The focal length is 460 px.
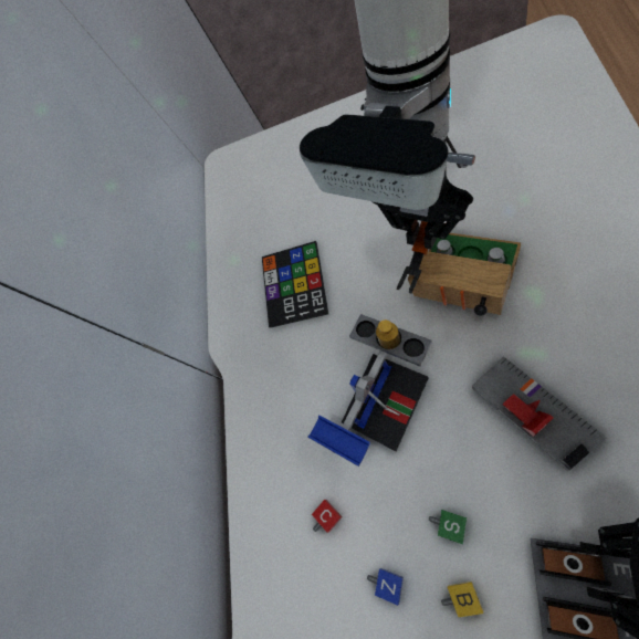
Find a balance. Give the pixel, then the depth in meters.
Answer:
(380, 385), 0.599 meters

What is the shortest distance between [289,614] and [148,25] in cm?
90.7

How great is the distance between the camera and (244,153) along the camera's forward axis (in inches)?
31.74

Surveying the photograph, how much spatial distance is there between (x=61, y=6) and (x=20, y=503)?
0.576m

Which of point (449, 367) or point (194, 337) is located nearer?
point (449, 367)

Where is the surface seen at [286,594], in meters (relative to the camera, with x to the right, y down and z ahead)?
(-0.049, 0.318, 0.564)

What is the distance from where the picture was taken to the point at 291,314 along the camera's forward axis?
67.1cm

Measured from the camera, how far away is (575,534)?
518 mm

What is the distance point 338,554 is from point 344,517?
39mm

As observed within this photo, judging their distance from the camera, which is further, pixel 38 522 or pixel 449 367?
pixel 449 367

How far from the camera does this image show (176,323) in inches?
24.64

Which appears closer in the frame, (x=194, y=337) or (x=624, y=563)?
(x=624, y=563)

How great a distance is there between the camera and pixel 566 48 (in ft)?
2.261

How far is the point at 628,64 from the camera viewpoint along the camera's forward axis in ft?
4.816

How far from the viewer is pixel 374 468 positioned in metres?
0.583

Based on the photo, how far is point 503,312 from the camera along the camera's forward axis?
60.0 centimetres

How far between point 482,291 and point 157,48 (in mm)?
674

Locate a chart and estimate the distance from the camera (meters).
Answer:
(295, 303), 0.675 meters

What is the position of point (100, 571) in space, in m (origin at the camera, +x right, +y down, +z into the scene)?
(-0.211, 0.236, 0.417)
